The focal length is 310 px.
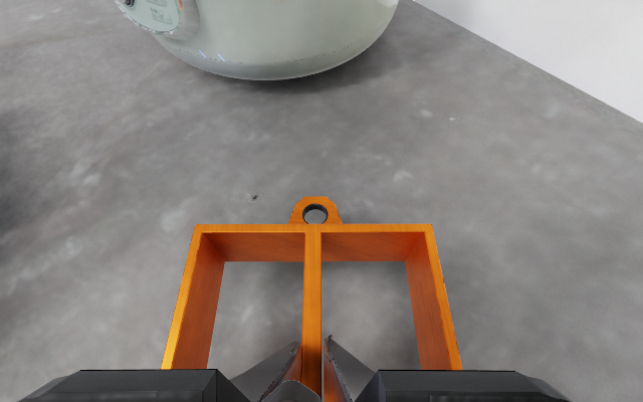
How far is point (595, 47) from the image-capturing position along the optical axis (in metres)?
0.25

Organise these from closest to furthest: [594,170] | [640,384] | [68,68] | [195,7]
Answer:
[640,384], [195,7], [594,170], [68,68]

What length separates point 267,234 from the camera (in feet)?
0.43

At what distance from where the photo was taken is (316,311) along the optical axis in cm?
11.3

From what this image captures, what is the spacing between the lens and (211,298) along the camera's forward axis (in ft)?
0.46

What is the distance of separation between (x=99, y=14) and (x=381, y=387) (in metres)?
0.44

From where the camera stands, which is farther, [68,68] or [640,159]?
[68,68]

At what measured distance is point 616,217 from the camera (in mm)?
208

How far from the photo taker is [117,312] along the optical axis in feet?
0.58

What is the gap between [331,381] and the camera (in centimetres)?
8.5

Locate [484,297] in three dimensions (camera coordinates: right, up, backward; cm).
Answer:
(9.7, -5.7, -18.1)

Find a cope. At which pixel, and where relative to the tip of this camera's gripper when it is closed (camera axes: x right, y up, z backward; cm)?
[208, 252], offset (-4.7, 3.5, -2.1)

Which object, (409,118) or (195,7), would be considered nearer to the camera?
(195,7)

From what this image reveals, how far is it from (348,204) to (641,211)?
0.20 meters

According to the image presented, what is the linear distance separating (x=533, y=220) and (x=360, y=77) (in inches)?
7.14

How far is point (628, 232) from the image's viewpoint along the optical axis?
203 mm

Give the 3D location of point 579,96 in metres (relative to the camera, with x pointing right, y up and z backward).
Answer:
(0.226, 0.091, -0.268)
